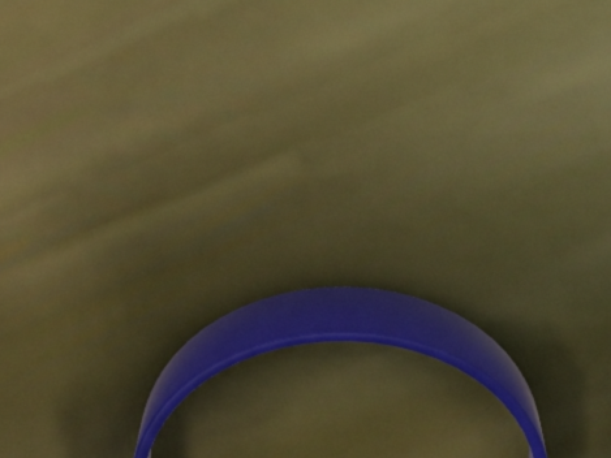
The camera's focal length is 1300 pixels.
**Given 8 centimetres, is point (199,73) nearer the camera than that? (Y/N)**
N

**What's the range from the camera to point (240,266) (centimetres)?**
18.6 centimetres

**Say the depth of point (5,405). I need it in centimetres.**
19.9 centimetres

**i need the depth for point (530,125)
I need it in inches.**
6.8 inches

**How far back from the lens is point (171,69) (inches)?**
6.7 inches

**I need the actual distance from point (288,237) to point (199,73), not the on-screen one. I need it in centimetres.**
2.7 centimetres

